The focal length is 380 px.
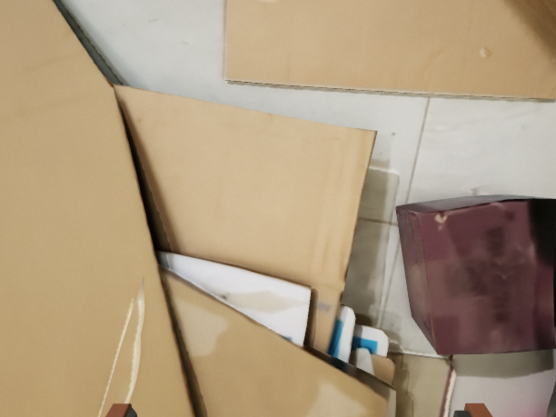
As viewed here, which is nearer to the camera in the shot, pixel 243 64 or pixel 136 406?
pixel 136 406

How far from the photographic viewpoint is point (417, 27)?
14.16 inches

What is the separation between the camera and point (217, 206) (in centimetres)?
33.6

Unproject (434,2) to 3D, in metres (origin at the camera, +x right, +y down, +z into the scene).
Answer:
(0.146, -0.191, 0.355)

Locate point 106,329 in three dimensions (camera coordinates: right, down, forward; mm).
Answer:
(-143, 102, 323)

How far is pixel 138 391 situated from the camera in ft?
1.024

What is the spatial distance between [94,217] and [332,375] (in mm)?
246

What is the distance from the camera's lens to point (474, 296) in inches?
12.72

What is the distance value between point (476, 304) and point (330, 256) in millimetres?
133

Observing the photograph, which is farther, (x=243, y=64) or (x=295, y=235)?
(x=243, y=64)

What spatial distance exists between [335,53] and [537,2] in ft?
0.629

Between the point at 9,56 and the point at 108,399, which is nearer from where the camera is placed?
the point at 108,399

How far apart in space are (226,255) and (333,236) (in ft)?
0.315

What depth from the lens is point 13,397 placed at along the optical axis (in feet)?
1.100

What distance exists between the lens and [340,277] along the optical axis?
0.334 m

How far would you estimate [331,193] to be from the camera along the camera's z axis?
335 millimetres

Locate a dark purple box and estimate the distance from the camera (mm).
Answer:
(491, 282), 317 mm

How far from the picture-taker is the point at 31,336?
338 millimetres
